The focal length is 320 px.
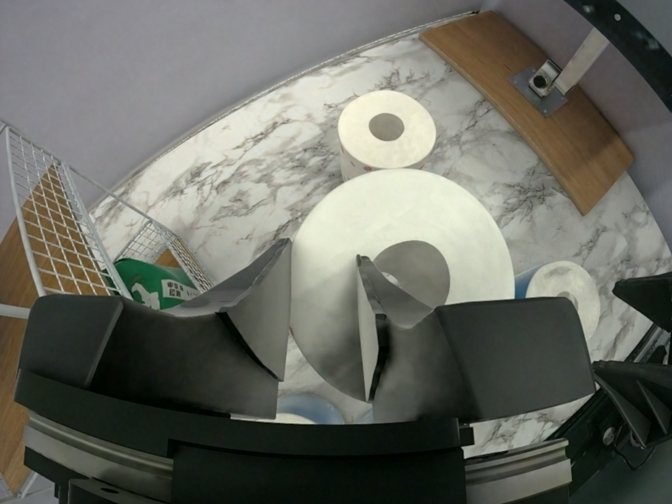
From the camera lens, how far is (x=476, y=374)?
0.102 ft

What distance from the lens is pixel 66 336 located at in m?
0.033

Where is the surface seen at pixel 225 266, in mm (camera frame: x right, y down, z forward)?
(-156, 20, 435)

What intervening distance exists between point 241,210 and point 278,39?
28.1 cm

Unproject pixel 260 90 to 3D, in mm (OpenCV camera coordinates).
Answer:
(-134, -287, 512)

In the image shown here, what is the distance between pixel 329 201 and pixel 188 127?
1.524ft

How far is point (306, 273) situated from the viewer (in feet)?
0.470

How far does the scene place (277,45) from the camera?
440 millimetres

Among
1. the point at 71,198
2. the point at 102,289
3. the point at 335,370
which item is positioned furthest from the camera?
the point at 71,198

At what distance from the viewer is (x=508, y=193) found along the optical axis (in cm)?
43.4

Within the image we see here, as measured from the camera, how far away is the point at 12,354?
0.548 ft

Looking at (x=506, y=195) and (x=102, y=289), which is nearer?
(x=102, y=289)

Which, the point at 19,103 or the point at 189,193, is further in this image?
the point at 189,193

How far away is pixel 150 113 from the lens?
0.412 metres

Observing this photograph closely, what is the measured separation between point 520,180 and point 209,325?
506mm

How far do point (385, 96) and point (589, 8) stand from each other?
0.260 metres

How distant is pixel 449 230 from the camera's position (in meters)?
0.146
